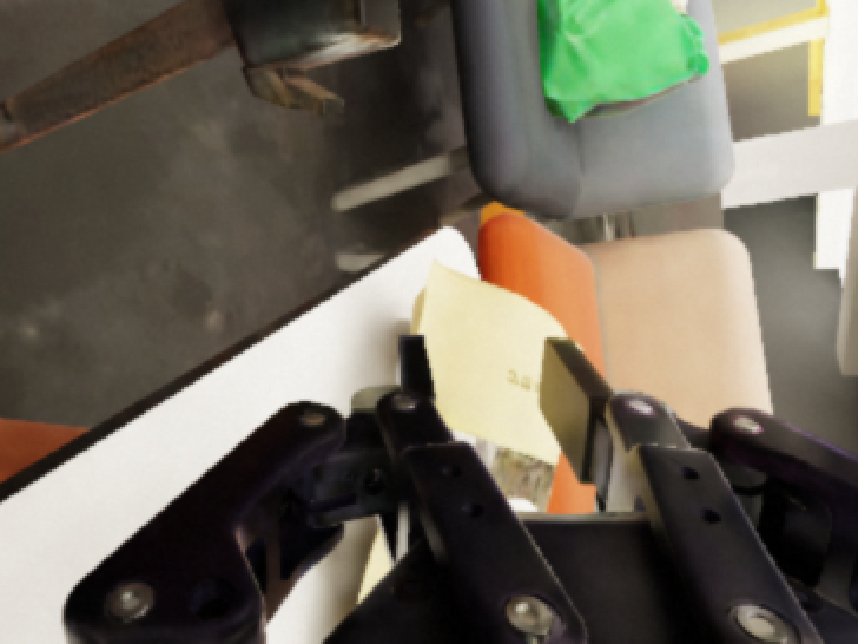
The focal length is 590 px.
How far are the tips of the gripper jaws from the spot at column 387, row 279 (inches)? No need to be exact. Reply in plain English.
From the end effector fingertips to the spot at column 387, row 279 it is 4 inches.
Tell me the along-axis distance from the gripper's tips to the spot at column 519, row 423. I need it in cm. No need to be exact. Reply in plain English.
The along-axis distance from the fingertips to the spot at column 519, row 423 works out to 5 centimeters.
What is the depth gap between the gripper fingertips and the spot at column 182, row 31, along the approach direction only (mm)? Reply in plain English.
In the pointing direction, the distance still to close between the jaws and the spot at column 182, row 31 is 22 millimeters.
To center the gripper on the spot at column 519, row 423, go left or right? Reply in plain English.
With the gripper as reference, the spot at column 519, row 423 sits to the right.
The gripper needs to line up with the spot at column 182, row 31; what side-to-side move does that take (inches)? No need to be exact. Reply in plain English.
To line the gripper up with the spot at column 182, row 31, it needs to move 3 inches to the left.
